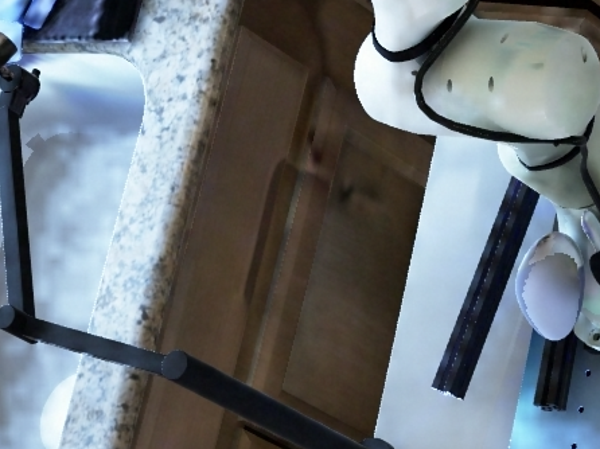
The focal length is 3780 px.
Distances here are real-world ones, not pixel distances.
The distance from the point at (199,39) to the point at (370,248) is 40 cm.
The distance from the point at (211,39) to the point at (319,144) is 24 cm.
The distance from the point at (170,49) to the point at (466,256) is 53 cm.
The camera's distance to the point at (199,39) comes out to 426 cm.
